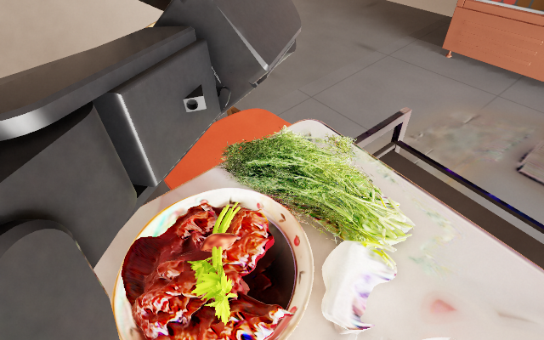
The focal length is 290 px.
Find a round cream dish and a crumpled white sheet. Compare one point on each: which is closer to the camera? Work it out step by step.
Round cream dish: at (283, 325), depth ≈ 31.2 cm
Crumpled white sheet: at (346, 263), depth ≈ 34.6 cm
Compare the depths: 31.2 < 34.6
Closer to the camera: round cream dish
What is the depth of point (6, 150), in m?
0.11
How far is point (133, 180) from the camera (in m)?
0.18
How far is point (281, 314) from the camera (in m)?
0.31
